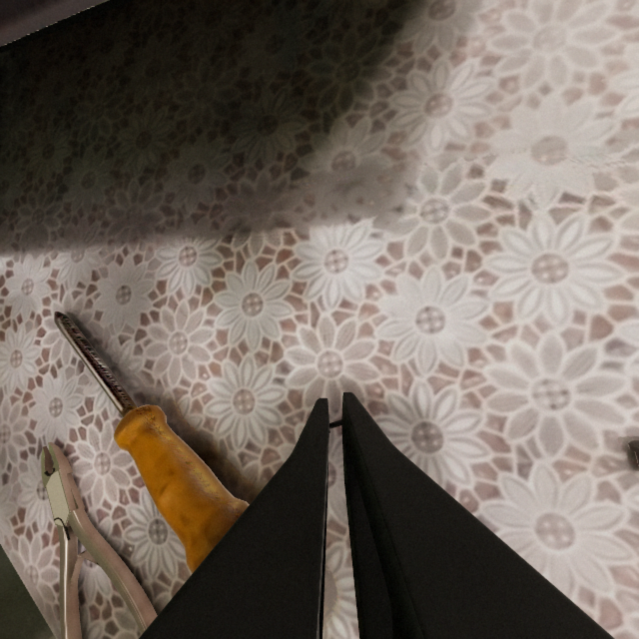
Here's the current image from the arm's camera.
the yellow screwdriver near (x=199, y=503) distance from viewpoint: 4.2in.
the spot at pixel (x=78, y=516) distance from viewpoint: 5.5in.
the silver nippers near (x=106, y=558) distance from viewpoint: 5.2in.
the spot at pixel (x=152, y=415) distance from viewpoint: 5.0in.
